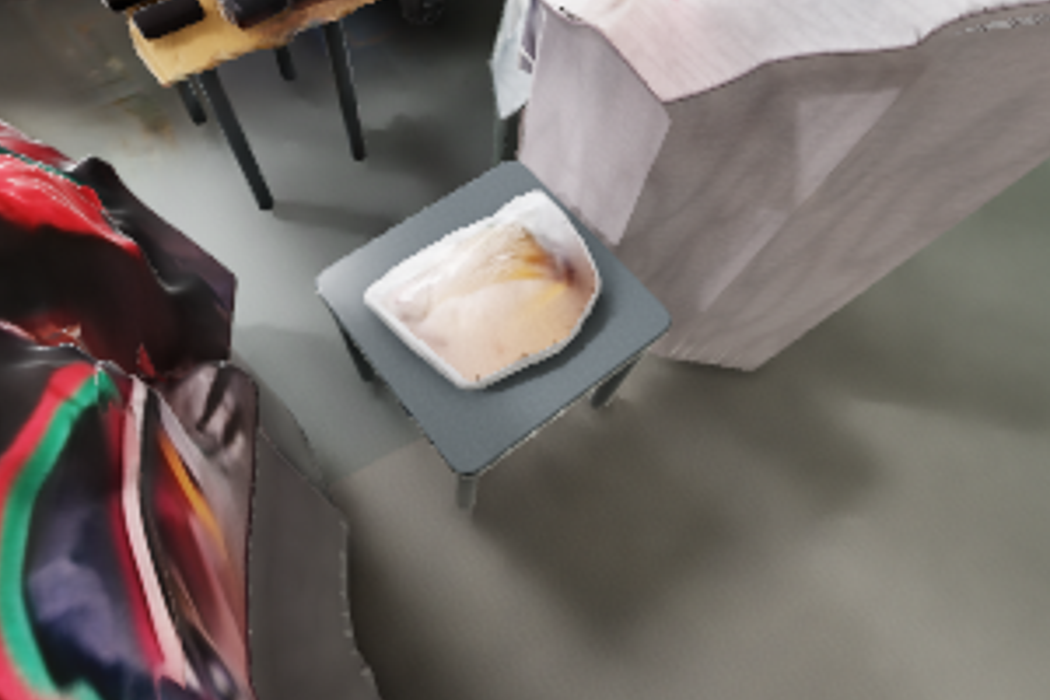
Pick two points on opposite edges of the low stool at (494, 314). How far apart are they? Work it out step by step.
Actual size: about 29.5 cm
Opposite edges: (392, 393), (594, 238)
Size in pixels = sqrt((594 - 392)^2 + (393 - 238)^2) = 255 px
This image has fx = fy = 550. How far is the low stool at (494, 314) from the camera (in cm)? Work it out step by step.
Depth = focal length * actual size / size in pixels = 550 * 29.5 / 255 = 63.6 cm
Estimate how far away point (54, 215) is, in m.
0.324
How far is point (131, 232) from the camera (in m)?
0.429
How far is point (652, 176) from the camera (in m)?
0.564
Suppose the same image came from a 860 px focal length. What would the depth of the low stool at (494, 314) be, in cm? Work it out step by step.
Depth = focal length * actual size / size in pixels = 860 * 29.5 / 255 = 99.5 cm
